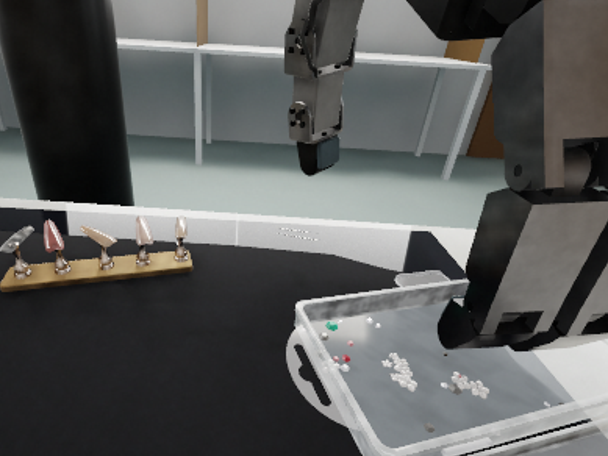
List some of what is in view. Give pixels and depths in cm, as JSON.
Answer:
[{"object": "wooden strip", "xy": [169, 261], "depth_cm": 23.9}]

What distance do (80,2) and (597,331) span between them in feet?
1.920

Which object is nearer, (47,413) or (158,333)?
(47,413)

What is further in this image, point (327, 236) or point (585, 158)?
point (327, 236)

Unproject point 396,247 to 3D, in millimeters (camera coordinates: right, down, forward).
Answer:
(67, 17, 307)

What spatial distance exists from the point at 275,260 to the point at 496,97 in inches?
6.50

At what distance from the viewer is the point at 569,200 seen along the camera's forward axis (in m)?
0.133

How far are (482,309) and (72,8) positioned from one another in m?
0.551

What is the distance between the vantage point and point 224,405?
6.20 inches

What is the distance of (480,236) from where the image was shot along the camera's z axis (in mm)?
156

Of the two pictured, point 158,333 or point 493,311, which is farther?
point 158,333

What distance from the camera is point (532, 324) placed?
162 mm

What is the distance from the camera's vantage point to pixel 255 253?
27.0cm

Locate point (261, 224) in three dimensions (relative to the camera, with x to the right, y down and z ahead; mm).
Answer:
(-39, -2, 312)

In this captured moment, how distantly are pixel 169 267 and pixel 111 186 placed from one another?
1.346 feet

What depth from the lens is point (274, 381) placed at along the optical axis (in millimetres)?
173

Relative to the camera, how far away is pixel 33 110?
1.533 ft

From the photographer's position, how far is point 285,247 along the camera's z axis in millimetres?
284
